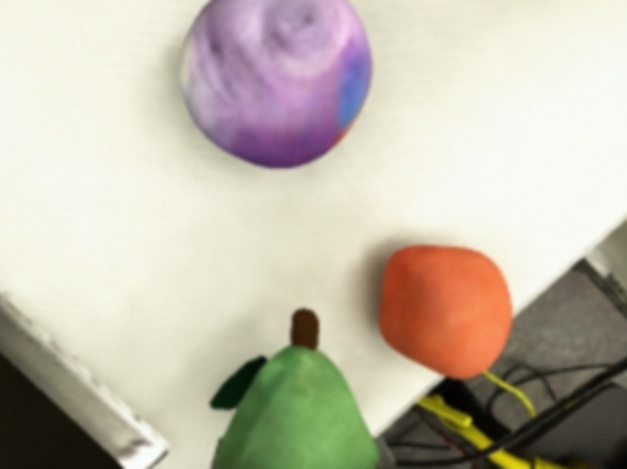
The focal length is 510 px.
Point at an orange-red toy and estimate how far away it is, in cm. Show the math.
Pixel: (419, 319)
Endpoints: (379, 306), (512, 317)
Span in pixels = √((512 − 379)² + (317 − 306)²) = 133 px
Real span ≈ 4.8 cm
Distance = focal length × real span / span in pixels = 510 × 4.8 / 133 = 18.4 cm
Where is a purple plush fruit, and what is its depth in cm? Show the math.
Pixel: (293, 84)
Endpoints: (192, 24), (361, 109)
Span in pixels = √((361 − 192)² + (109 − 24)²) = 189 px
Real span ≈ 6.1 cm
Distance = focal length × real span / span in pixels = 510 × 6.1 / 189 = 16.5 cm
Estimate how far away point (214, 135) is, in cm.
17.3
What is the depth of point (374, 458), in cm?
18.0
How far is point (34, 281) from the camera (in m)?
0.23
